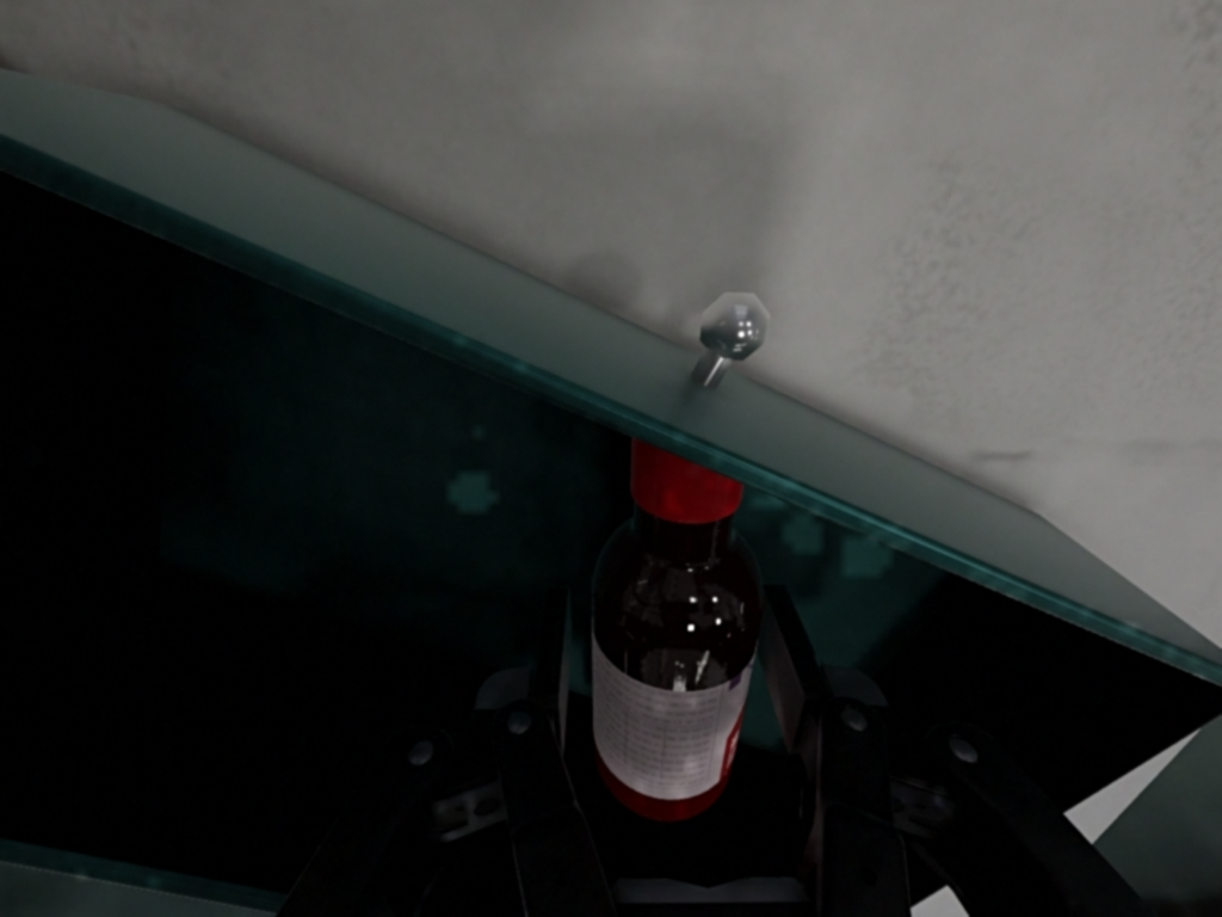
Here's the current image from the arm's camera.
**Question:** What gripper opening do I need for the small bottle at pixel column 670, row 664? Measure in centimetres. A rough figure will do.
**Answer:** 4

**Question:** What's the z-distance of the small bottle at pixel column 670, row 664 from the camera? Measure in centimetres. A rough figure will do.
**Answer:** 11

